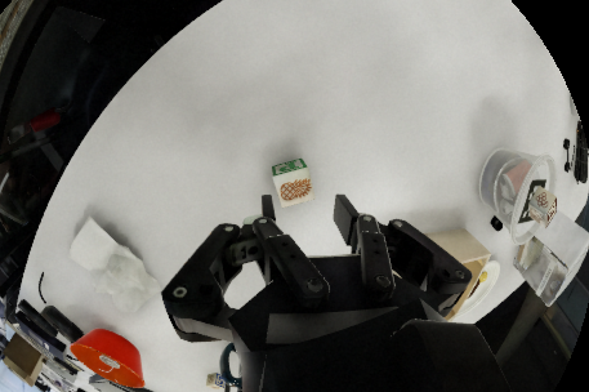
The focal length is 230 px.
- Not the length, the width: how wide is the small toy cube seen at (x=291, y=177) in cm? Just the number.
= 2.9
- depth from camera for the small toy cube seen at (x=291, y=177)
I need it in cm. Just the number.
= 17.9
